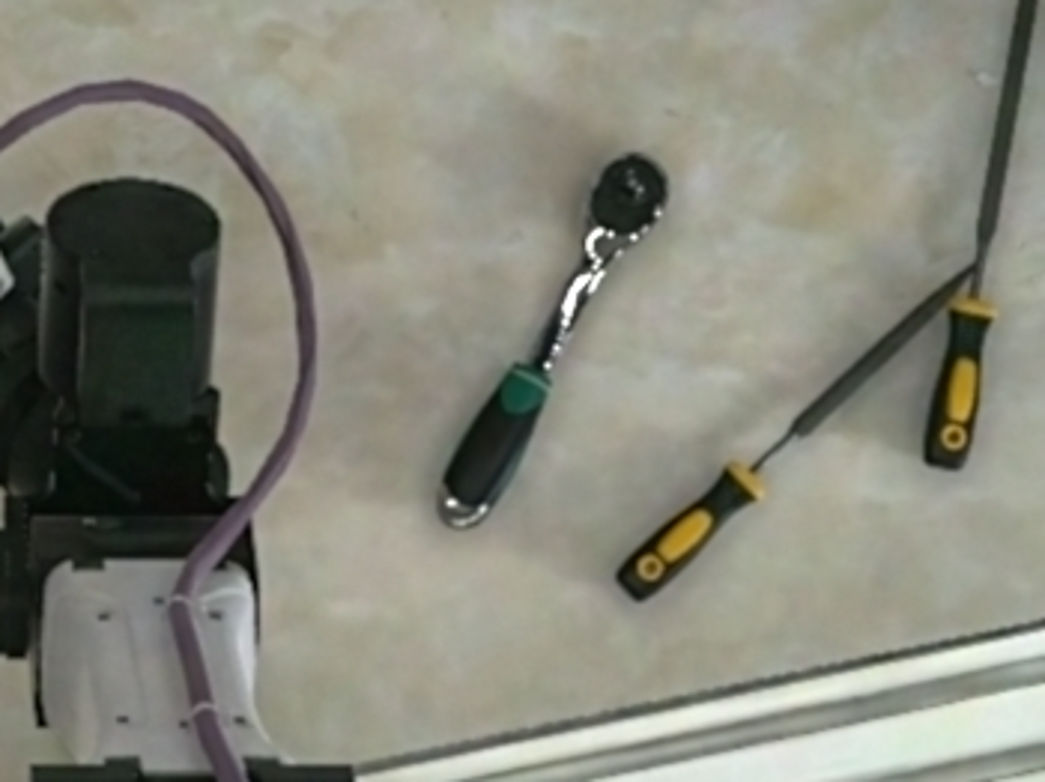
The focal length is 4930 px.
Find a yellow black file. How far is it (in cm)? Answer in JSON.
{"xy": [682, 532], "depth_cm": 174.2}
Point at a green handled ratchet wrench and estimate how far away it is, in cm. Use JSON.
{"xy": [640, 180], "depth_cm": 174.0}
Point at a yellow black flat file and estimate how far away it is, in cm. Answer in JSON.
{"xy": [941, 419], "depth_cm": 174.6}
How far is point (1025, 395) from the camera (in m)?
1.761
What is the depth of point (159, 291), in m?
1.545
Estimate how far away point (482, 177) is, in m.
1.764
